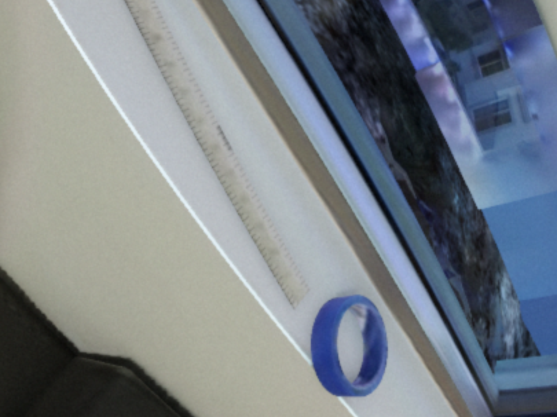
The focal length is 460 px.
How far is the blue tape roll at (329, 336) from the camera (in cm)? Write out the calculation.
Actual span ~ 9.3 cm
Edges: (349, 296), (349, 396)
Span in pixels = 396 - 296 = 100 px
Distance = focal length * actual span / span in pixels = 460 * 9.3 / 100 = 42.8 cm
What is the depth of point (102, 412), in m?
0.506
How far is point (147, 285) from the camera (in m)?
0.435
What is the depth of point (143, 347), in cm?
54.3
